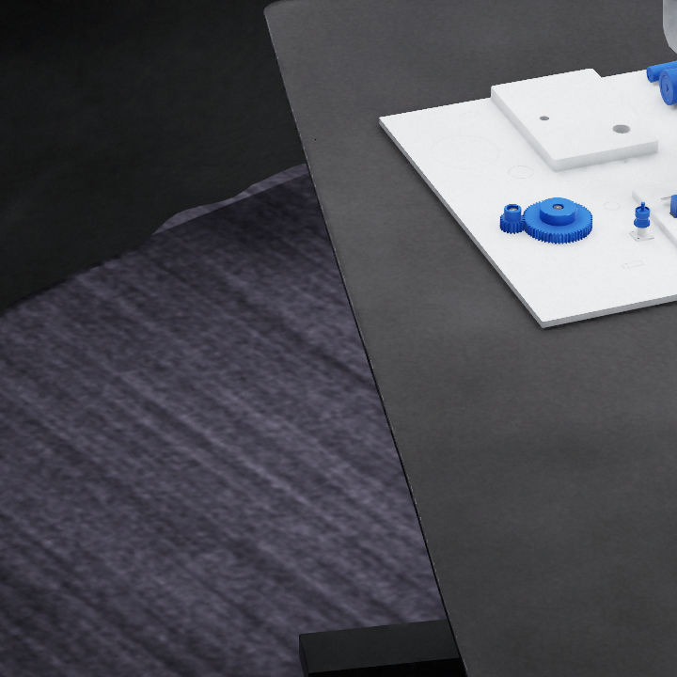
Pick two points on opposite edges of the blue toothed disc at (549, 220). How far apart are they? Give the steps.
Actual size ≈ 6.1 cm
Edges: (523, 220), (592, 220)
Size in pixels = 592 - 523 = 69 px
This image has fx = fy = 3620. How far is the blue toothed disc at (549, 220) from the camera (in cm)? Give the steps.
Depth = focal length × actual size / size in pixels = 3620 × 6.1 / 69 = 320.0 cm
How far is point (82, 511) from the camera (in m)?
4.12
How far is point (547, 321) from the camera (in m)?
3.09
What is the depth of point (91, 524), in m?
4.11
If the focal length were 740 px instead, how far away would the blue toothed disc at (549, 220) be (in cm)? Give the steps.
Depth = focal length × actual size / size in pixels = 740 × 6.1 / 69 = 65.4 cm
